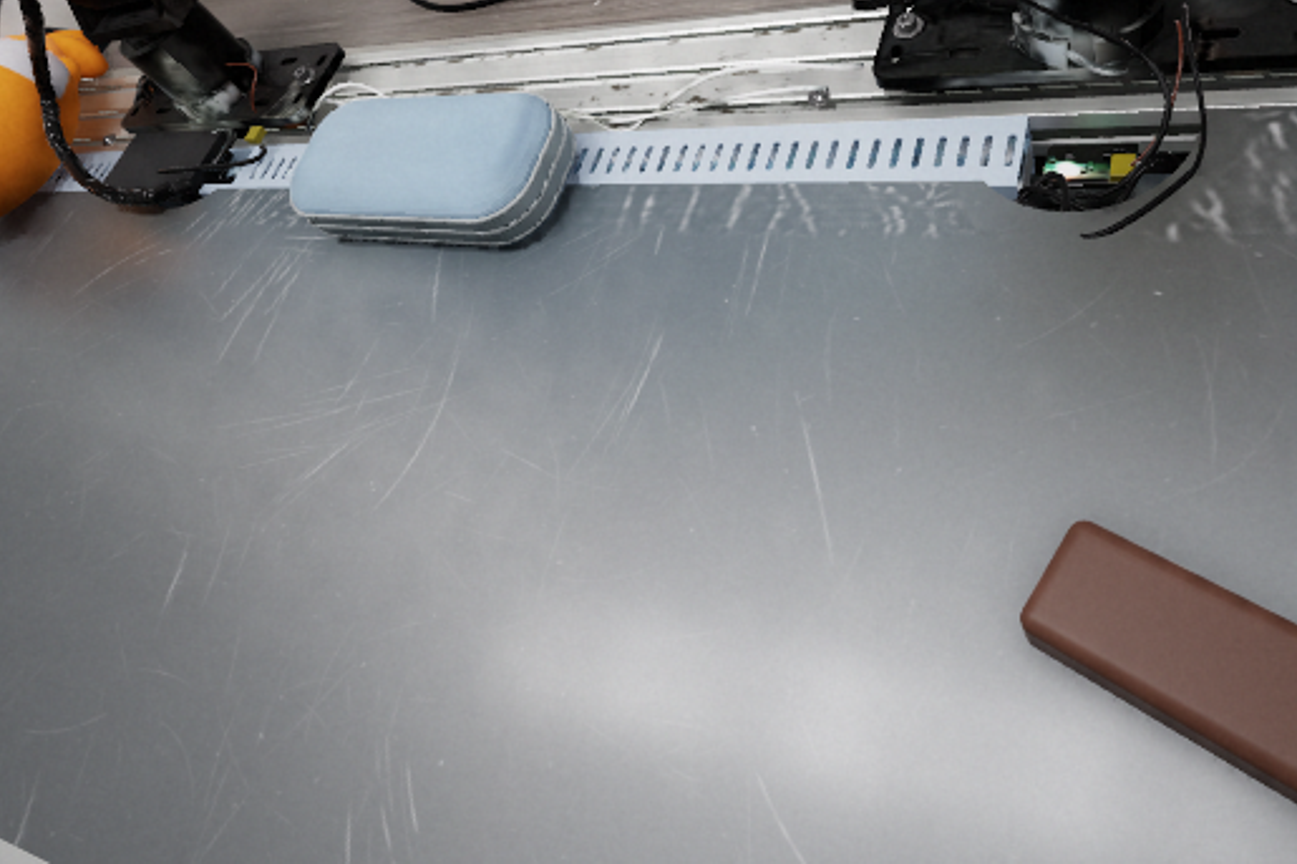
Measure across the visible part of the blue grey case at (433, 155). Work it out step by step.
Actual span: about 8.9 cm
Endpoints: (433, 96), (433, 241)
Span in the image = 241 - 96 = 145 px
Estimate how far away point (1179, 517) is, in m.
0.321
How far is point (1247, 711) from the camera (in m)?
0.262
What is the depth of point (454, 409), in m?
0.464
